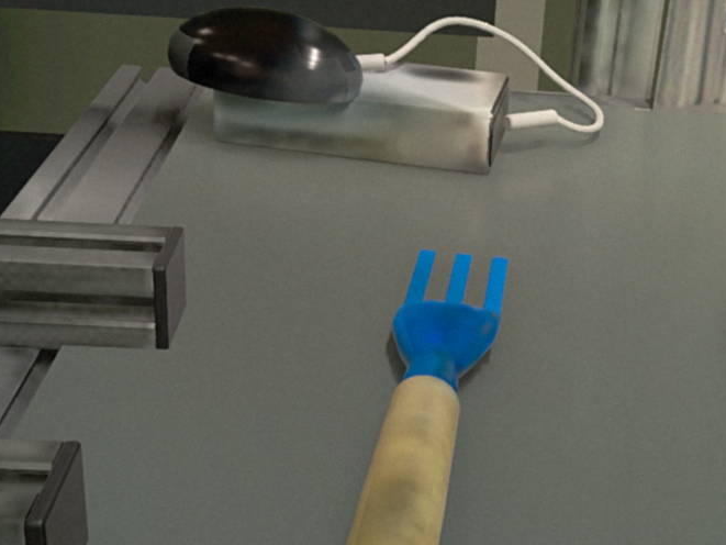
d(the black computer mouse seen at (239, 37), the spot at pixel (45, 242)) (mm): 149
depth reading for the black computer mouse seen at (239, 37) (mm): 496
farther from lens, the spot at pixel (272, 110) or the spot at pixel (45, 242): spot at pixel (272, 110)
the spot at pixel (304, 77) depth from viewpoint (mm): 489
